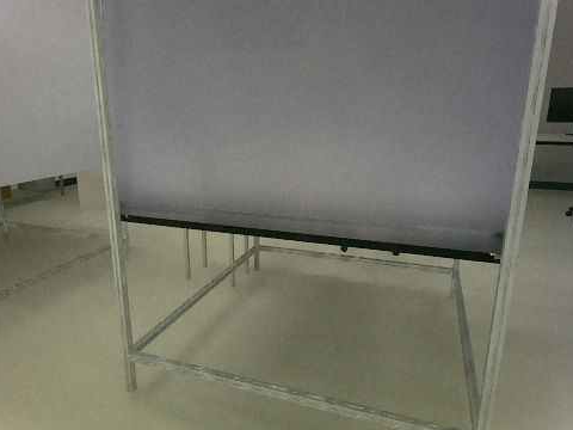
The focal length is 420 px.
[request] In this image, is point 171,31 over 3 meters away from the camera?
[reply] No.
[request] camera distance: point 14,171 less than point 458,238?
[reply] No.
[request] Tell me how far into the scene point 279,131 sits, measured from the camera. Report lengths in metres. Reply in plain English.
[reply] Maybe 1.18 meters.
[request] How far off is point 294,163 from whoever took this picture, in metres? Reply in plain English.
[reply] Roughly 1.19 meters from the viewpoint.
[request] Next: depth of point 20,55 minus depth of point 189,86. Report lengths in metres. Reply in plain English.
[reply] 0.71 meters behind.
